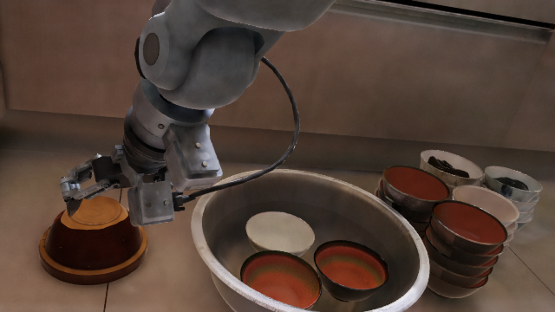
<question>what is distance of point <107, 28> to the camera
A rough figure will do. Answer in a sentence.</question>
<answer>The range from the camera to point <107, 28> is 87 centimeters.</answer>
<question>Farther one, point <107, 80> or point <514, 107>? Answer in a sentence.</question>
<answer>When point <107, 80> and point <514, 107> are compared by camera distance, the farther is point <514, 107>.</answer>
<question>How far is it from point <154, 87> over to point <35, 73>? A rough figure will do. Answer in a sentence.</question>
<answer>The distance from point <154, 87> to point <35, 73> is 58 centimeters.</answer>
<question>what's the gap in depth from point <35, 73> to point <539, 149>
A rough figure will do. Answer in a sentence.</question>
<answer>Depth-wise, point <539, 149> exceeds point <35, 73> by 35 centimeters.</answer>
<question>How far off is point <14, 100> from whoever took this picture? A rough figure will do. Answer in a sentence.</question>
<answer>Point <14, 100> lies at roughly 90 centimeters from the camera.</answer>
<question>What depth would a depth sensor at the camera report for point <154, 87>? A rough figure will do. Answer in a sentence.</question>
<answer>The camera is separated from point <154, 87> by 43 centimeters.</answer>
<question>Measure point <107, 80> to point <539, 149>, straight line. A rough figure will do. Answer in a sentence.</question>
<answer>Going straight from point <107, 80> to point <539, 149> covers 108 centimeters.</answer>
